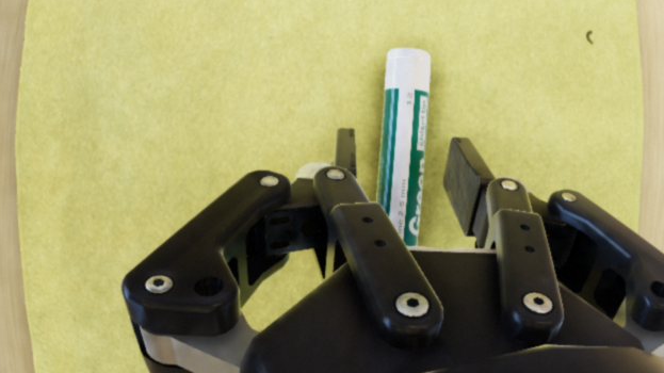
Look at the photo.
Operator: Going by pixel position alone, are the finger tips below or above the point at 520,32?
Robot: In the photo, the finger tips are below the point at 520,32.
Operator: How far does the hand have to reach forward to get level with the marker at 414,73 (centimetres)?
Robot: Close to 1.5 centimetres.
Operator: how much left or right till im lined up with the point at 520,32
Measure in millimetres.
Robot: 60 millimetres to the right, more or less.
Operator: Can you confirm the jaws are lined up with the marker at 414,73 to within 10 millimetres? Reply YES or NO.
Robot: NO
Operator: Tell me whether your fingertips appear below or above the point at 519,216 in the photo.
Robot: In the photo, the fingertips are above the point at 519,216.
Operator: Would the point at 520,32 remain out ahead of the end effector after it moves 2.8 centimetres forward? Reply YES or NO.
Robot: YES
